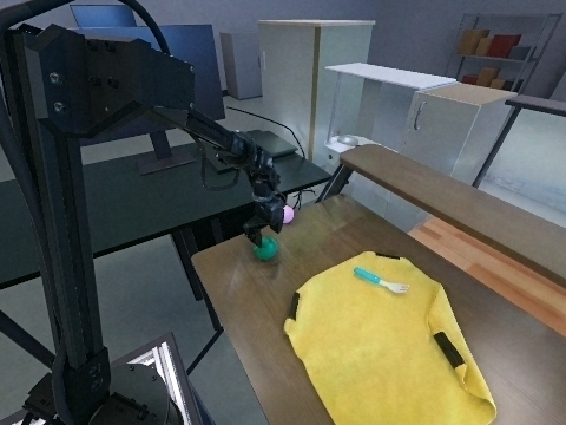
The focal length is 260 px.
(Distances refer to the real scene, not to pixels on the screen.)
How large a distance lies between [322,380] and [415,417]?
0.391ft

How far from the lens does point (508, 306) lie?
1.448ft

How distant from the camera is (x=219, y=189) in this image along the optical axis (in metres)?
0.37

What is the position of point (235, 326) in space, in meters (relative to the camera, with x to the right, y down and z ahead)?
(-0.076, 0.186, 0.425)

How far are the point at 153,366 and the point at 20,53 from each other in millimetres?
389

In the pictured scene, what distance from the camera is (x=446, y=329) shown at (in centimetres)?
40.5

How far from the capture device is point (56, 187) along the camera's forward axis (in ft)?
0.48

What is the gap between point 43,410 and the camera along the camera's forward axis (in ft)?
0.66

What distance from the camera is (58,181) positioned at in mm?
146

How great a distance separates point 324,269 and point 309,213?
18.5cm

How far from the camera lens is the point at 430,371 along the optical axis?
1.188 feet

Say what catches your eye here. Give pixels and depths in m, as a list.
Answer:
- yellow cloth (343, 348): 0.390 m
- fork (372, 278): 0.480 m

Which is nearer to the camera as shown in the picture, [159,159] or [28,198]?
[28,198]

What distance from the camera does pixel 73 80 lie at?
0.14m

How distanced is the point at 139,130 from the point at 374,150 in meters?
0.84

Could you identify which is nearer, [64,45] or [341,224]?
[64,45]

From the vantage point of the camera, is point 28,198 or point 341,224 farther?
point 341,224

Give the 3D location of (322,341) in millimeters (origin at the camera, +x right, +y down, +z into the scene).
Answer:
(63, 199, 399)
